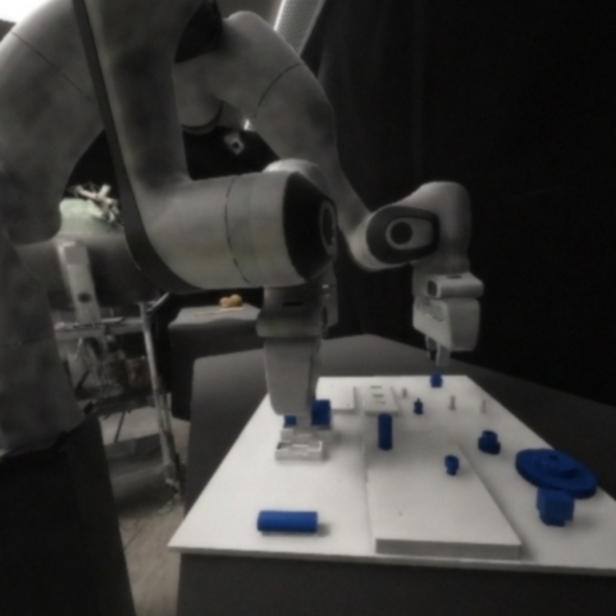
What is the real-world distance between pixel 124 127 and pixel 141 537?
1.689 m

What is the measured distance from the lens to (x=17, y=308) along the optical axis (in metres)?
0.391

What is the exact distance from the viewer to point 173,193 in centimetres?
23.7

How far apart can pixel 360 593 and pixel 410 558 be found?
4.4 cm

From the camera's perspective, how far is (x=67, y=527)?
0.399m

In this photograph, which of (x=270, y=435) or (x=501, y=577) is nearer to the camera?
(x=501, y=577)

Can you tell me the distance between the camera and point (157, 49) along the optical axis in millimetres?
223

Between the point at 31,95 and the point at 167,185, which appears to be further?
the point at 31,95

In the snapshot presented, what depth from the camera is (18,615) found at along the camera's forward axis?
38.4cm

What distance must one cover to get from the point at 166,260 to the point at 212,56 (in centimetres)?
31.4

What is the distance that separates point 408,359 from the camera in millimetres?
696

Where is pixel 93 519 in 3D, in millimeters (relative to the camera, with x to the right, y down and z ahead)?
(-335, 337, 443)

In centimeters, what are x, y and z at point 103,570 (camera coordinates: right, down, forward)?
(-32.9, 43.0, 45.0)

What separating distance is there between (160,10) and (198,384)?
1.843ft

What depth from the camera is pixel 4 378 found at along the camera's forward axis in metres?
0.378

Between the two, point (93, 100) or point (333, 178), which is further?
point (333, 178)

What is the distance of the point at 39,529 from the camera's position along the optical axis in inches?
15.25
